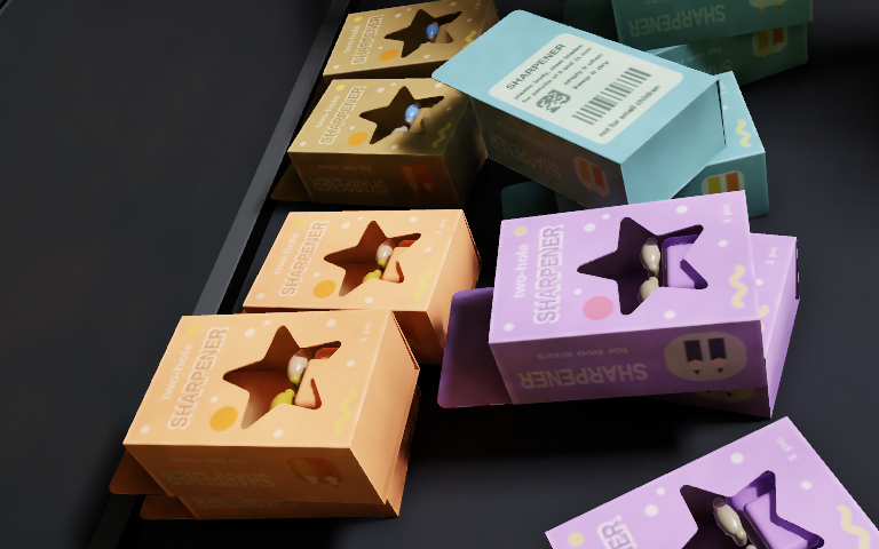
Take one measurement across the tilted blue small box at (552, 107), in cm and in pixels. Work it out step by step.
True size ≈ 11.0 cm
Edge pixels: (438, 68), (709, 162)
Size in the image = √((709 - 438)² + (162 - 68)²) = 287 px
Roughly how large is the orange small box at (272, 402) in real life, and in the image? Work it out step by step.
True size ≈ 8.3 cm
Edge pixels: (143, 398), (409, 407)
Size in the image = √((409 - 143)² + (407 - 398)²) = 266 px
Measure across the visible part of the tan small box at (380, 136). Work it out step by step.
True size ≈ 5.9 cm
Edge pixels: (377, 205), (383, 79)
Size in the image = √((383 - 377)² + (205 - 79)²) = 126 px
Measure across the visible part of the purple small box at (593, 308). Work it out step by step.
True size ≈ 5.9 cm
Edge pixels: (584, 210), (602, 397)
Size in the image = √((602 - 584)² + (397 - 210)²) = 188 px
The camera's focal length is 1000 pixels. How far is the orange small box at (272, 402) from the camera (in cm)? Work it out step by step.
Distance from the camera = focal length × true size / size in the image = 1000 × 8.3 / 266 = 31.2 cm
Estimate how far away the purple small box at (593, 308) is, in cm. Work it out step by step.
Distance from the camera = focal length × true size / size in the image = 1000 × 5.9 / 188 = 31.4 cm
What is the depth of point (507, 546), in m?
0.315
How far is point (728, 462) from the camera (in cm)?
27.8
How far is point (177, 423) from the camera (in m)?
0.303
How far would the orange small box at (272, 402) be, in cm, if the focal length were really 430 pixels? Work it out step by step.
Distance from the camera = focal length × true size / size in the image = 430 × 8.3 / 266 = 13.4 cm
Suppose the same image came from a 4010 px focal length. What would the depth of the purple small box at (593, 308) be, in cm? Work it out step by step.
Distance from the camera = focal length × true size / size in the image = 4010 × 5.9 / 188 = 125.8 cm
